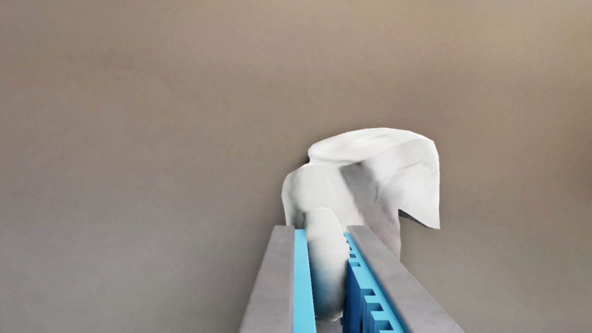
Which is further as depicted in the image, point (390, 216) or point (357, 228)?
point (390, 216)

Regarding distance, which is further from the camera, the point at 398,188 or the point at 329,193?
the point at 398,188

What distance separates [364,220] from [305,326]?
0.068 meters

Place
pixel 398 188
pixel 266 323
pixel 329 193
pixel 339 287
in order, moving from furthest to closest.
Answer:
pixel 398 188
pixel 329 193
pixel 339 287
pixel 266 323

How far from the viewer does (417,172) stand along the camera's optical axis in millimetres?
112

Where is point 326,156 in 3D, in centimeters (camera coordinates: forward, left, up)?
(13.3, -1.5, 0.5)

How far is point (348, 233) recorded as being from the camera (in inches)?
2.84

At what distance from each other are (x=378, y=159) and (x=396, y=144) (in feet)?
0.034

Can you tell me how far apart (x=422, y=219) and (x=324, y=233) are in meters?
0.070

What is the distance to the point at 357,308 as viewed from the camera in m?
0.048

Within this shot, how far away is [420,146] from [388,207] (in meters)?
0.030

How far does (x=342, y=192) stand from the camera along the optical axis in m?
0.097

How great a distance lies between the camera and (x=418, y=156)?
112 mm

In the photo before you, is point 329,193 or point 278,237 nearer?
point 278,237

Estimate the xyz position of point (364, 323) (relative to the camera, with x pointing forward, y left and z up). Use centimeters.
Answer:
(4.3, -1.1, -2.5)

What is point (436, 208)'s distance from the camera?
0.115m

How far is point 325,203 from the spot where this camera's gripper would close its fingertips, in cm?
1.8

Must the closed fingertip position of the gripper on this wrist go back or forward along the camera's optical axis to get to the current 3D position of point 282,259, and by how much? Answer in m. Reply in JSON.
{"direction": "back", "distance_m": 0.022}

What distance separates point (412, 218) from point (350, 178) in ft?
0.123

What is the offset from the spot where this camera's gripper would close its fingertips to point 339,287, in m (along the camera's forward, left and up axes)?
(-0.018, -0.003, 0.002)

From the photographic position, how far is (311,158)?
13.4 centimetres

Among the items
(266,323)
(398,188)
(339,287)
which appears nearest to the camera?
(266,323)

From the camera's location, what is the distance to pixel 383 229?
10.1 centimetres

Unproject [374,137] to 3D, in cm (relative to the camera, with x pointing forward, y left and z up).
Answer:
(12.6, -3.8, 1.4)

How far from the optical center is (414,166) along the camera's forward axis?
0.365ft
